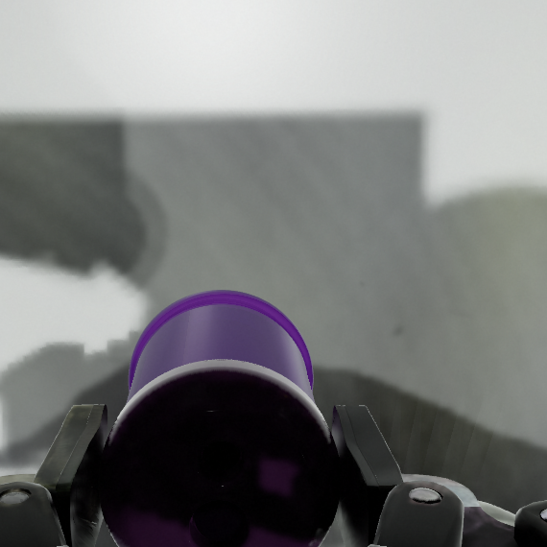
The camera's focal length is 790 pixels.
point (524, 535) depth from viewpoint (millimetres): 121
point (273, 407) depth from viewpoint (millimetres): 145
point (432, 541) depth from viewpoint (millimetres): 115
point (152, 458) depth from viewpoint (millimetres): 144
